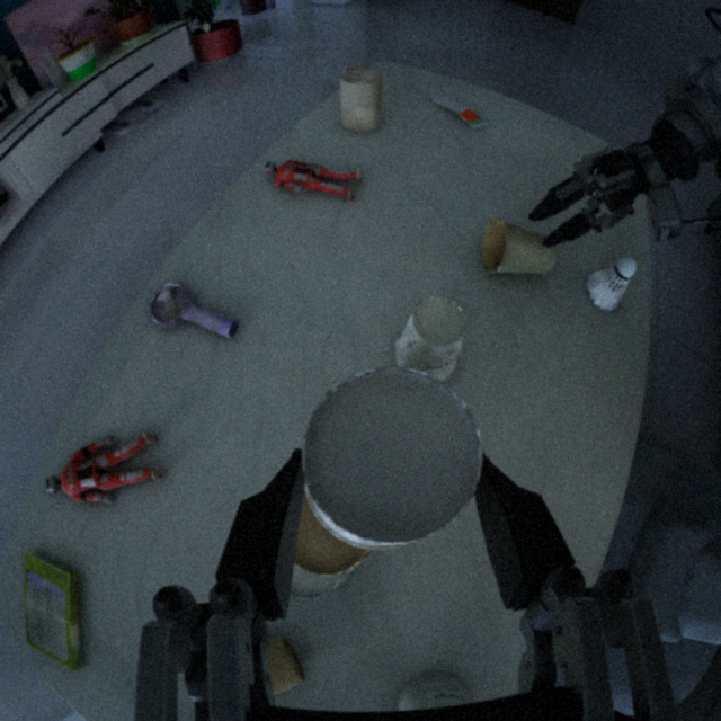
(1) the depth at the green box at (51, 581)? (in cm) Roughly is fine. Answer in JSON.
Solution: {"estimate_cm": 28}
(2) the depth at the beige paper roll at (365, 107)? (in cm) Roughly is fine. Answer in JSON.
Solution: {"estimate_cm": 54}
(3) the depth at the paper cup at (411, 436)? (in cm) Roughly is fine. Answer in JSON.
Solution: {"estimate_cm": 11}
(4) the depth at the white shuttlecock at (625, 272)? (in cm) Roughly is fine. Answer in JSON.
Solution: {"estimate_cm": 39}
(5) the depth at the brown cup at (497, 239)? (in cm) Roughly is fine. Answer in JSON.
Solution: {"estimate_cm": 46}
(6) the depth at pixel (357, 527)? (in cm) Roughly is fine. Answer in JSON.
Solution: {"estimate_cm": 10}
